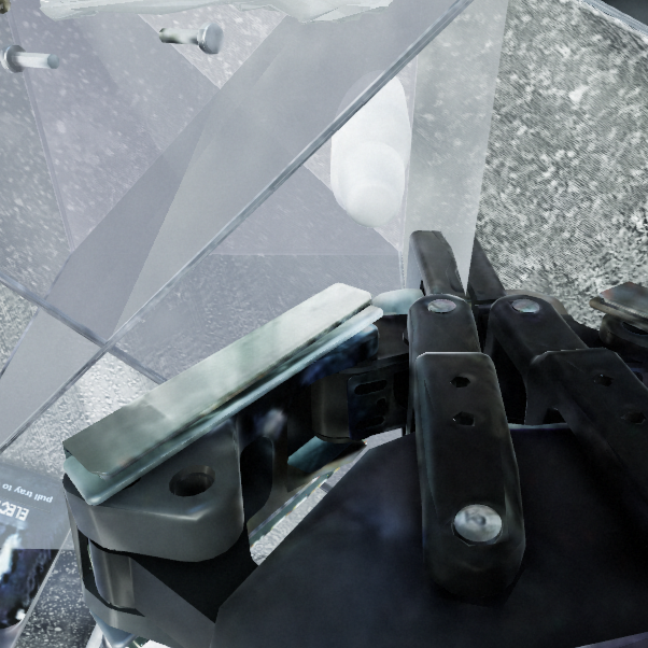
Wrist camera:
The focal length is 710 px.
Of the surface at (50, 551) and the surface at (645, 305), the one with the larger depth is the surface at (50, 551).
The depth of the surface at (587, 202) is 316mm.
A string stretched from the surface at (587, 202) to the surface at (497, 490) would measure 265mm.
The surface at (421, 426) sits 93mm from the camera.
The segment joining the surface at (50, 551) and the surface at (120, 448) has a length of 370mm.
